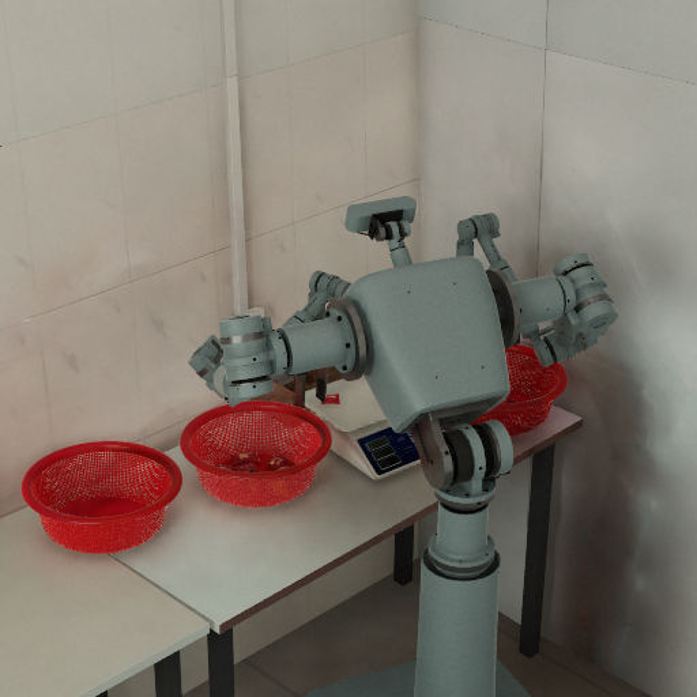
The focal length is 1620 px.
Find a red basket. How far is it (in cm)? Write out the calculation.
Location: (79, 528)
Opposite edges: (23, 497), (175, 497)
Apparent span = 175 - 23 = 152 px
Real span: about 32.6 cm
Depth = focal length * real span / apparent span = 1620 * 32.6 / 152 = 347.4 cm
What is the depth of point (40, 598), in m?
3.36
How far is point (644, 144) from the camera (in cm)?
368.4
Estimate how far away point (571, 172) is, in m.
3.87
